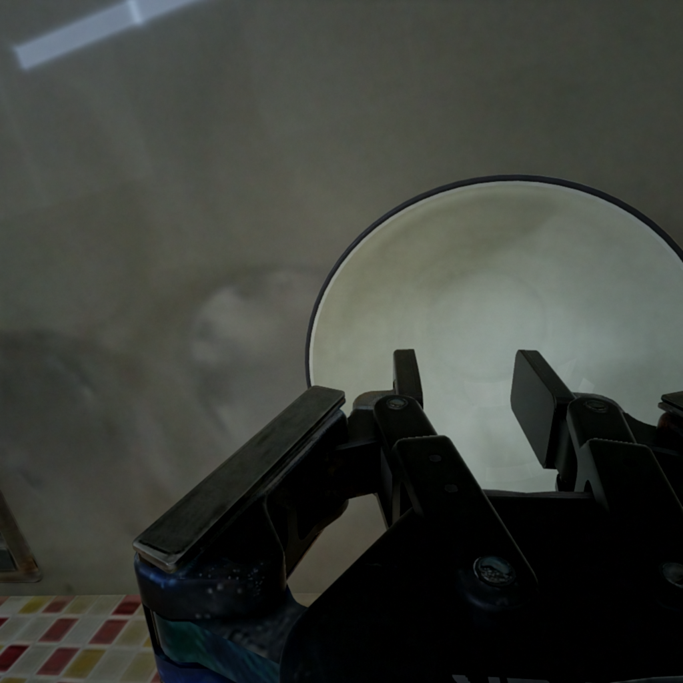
How far away from the viewer does pixel column 117, row 116 sit?
about 271 millimeters
How far back from the lens is pixel column 62, row 115?
about 278 millimeters
depth of pixel column 233, row 43
about 245 millimeters
Camera distance of pixel column 31, row 490?
about 391 millimeters
